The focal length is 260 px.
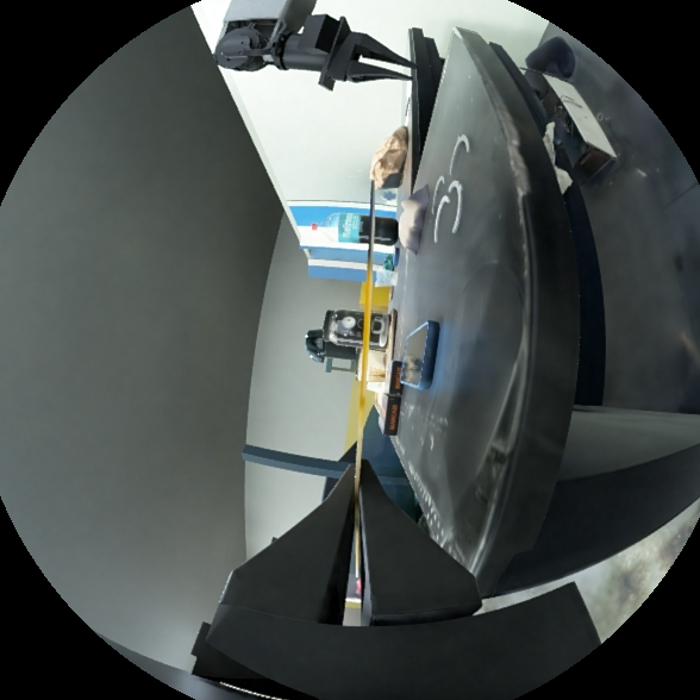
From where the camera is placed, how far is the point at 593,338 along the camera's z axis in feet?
1.75

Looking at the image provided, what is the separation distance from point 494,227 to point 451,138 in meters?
0.20

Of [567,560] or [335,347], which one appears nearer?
[567,560]

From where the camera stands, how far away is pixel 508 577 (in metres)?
0.09

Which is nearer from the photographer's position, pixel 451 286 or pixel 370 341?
pixel 451 286

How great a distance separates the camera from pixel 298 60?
0.555ft

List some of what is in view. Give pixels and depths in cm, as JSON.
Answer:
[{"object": "large cola bottle", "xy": [351, 233], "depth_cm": 87.6}, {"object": "phone", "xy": [426, 337], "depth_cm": 28.1}, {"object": "white cloth", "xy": [408, 233], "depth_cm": 43.8}, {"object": "crumpled brown paper bag", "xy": [387, 160], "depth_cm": 73.5}]

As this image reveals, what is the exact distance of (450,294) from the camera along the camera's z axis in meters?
0.25

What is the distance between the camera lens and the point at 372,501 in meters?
0.07

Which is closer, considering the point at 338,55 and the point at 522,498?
the point at 522,498

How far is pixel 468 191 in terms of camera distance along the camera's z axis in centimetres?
20.1

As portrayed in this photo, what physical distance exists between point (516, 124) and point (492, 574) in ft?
0.98

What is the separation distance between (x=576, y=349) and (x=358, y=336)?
0.61m

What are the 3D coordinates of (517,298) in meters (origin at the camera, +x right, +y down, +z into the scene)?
(0.091, -0.029, 0.123)

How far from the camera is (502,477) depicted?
105 millimetres

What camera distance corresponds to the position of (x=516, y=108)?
0.12 m

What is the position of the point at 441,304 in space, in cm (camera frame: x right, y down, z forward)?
(10.5, -5.3, 28.9)

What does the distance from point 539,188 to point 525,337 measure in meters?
0.10
